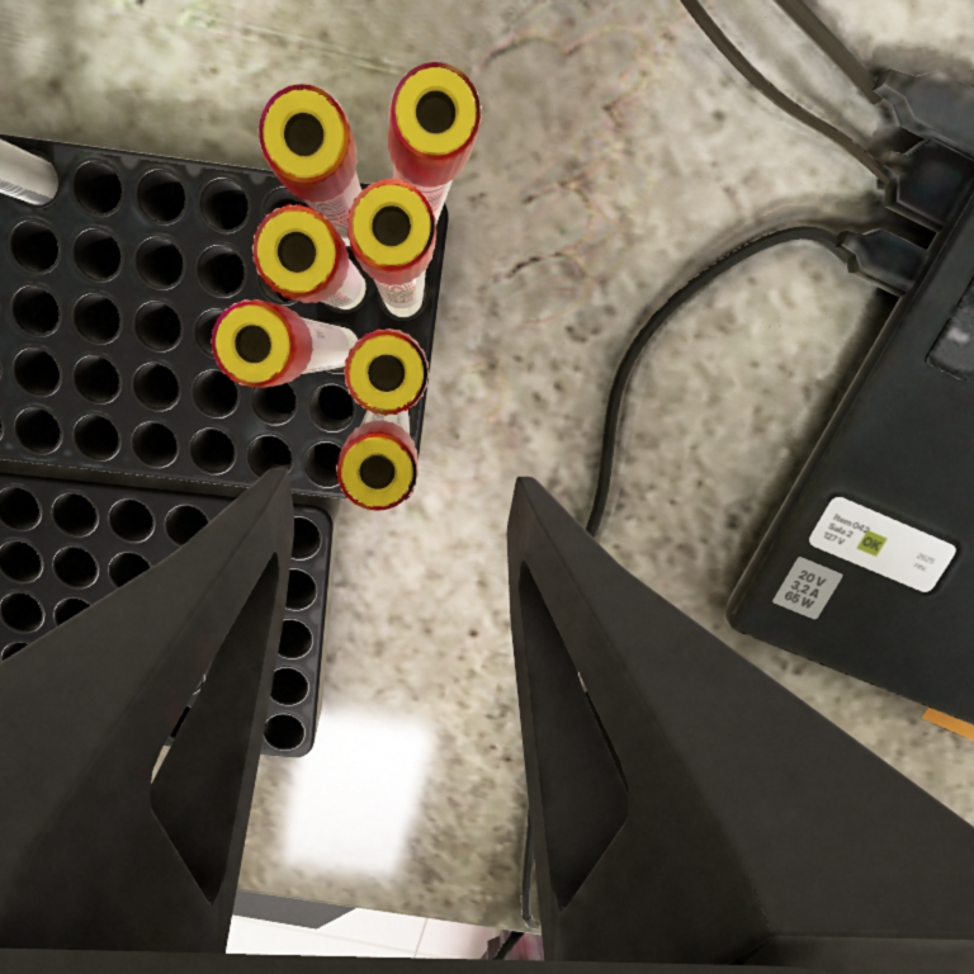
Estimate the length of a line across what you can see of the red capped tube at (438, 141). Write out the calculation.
Actual size ≈ 1.5 cm
Edge pixels: (388, 116), (469, 156)
Size in pixels = √((469 − 388)² + (156 − 116)²) = 90 px
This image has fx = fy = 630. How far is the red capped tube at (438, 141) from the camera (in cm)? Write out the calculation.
Distance from the camera = focal length × actual size / size in pixels = 630 × 1.5 / 90 = 10.5 cm
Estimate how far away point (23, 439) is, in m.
0.200
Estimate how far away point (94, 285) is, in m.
0.187
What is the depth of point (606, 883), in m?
0.065
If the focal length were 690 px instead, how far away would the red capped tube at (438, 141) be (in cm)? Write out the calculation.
Distance from the camera = focal length × actual size / size in pixels = 690 × 1.5 / 90 = 11.5 cm
